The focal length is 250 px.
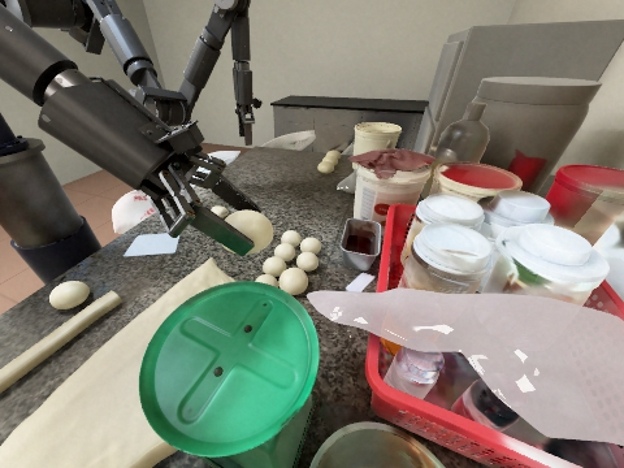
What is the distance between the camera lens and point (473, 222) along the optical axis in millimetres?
503

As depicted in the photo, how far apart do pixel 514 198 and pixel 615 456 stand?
0.39 metres

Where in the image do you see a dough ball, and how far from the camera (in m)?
(250, 219), 0.275 m

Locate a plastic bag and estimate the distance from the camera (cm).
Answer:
(521, 351), 28.3 cm

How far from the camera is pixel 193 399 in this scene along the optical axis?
7.92 inches

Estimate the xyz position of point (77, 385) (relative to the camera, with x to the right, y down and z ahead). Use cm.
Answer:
(-35.5, 22.7, 33.4)

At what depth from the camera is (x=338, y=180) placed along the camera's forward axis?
1033mm

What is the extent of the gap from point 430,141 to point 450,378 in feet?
4.46

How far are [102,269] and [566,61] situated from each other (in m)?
1.82

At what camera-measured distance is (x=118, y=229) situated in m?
1.35

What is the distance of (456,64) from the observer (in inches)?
49.85

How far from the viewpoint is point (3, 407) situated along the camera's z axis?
32.1 centimetres

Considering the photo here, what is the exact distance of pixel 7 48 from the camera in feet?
0.52

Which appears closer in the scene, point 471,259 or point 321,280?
point 471,259

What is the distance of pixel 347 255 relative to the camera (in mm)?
583

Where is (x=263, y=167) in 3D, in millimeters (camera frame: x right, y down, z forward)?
(-238, -307, 1122)

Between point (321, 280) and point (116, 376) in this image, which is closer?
point (116, 376)

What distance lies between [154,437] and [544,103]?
44.84 inches

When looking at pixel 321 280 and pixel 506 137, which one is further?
pixel 506 137
